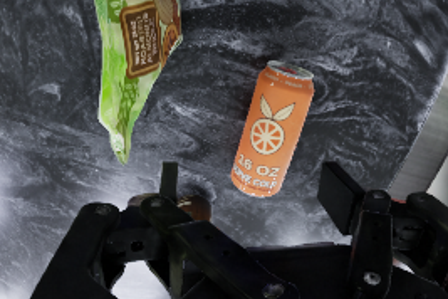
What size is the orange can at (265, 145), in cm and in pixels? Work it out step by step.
Actual size ≈ 15.9 cm
Edge pixels: (249, 194), (292, 65)
Apparent size = sqrt((292 - 249)^2 + (194 - 65)^2) = 136 px
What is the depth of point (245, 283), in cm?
7.0
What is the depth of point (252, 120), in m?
0.369
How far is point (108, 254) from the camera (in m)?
0.113
